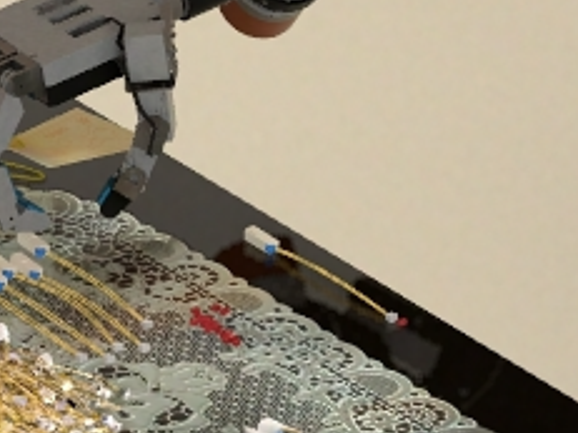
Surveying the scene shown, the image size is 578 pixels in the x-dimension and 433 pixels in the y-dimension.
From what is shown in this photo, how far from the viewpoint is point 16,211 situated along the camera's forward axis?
4267mm

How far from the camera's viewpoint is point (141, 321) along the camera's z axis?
4200 mm

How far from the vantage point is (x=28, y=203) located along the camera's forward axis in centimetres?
428.3

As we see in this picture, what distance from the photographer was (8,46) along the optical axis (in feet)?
13.971

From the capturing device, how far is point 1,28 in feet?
14.039

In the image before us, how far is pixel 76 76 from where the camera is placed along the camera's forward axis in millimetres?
4244

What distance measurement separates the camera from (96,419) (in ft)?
13.257

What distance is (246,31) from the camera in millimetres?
4465
